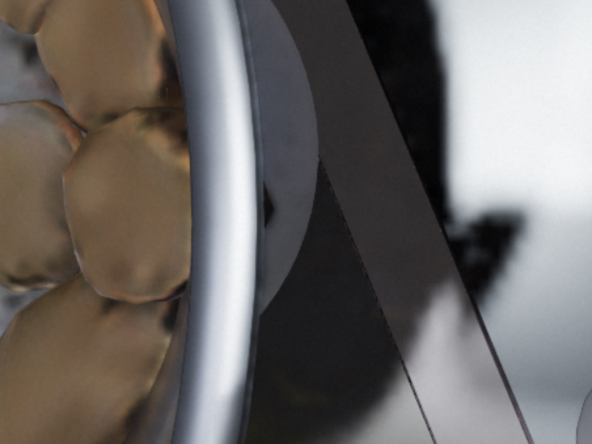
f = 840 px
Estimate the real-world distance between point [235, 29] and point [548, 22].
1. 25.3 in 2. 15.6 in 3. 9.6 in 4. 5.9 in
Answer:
3
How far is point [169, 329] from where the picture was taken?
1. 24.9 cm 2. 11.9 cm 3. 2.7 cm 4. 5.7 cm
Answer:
1
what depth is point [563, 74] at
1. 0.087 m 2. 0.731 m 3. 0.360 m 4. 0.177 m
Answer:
3
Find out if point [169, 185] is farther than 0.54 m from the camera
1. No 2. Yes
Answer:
1
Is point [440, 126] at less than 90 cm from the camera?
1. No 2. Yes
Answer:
2
